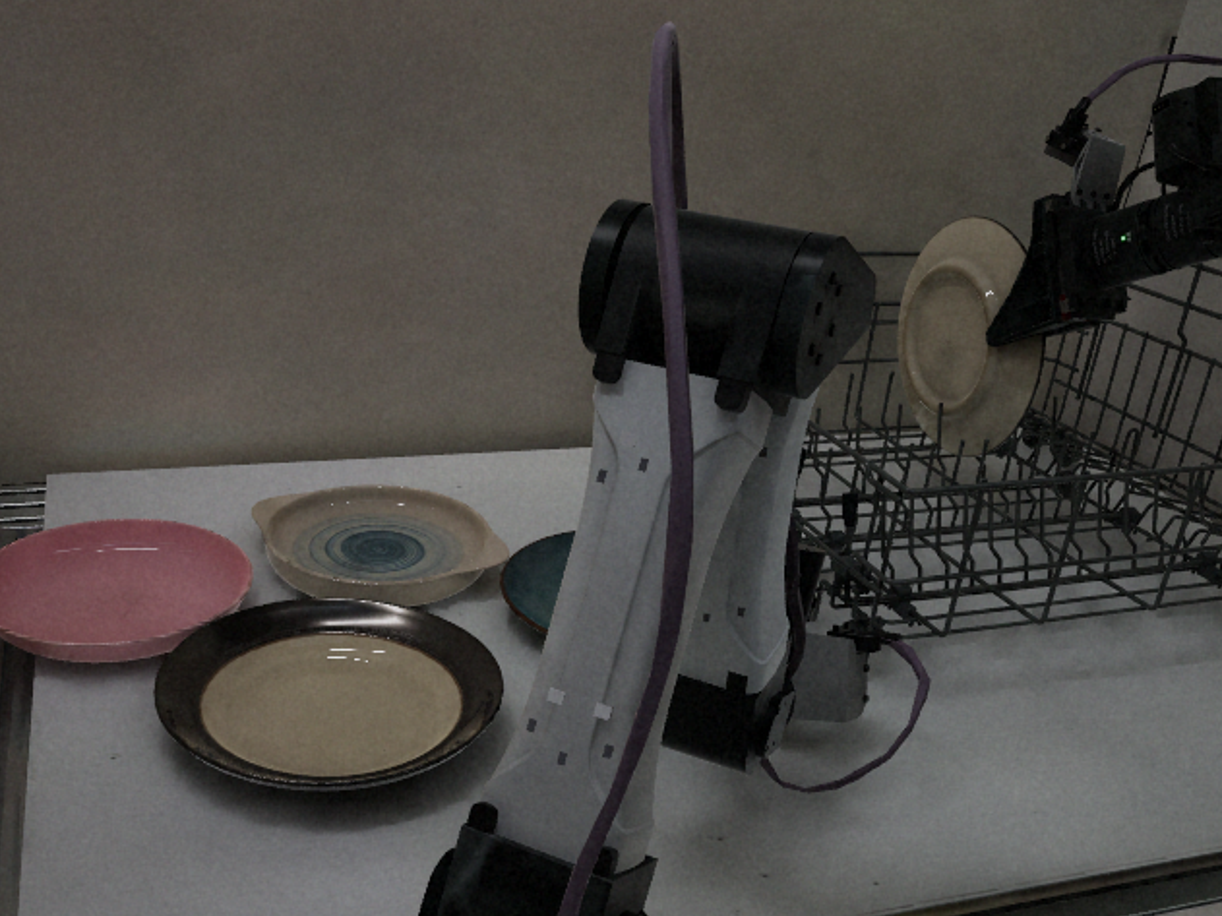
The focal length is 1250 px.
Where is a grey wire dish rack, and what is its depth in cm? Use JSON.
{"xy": [899, 593], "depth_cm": 95.8}
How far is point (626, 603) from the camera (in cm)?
48.0
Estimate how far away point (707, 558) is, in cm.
51.1
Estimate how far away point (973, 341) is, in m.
1.11
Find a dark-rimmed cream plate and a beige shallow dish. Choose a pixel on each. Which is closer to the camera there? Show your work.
Dark-rimmed cream plate: at (397, 663), depth ≈ 89.4 cm
Beige shallow dish: at (370, 547), depth ≈ 104.5 cm
Compare the depths: 89.4 < 104.5
Answer: dark-rimmed cream plate
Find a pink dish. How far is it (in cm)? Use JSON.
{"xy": [26, 593], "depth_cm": 94.4}
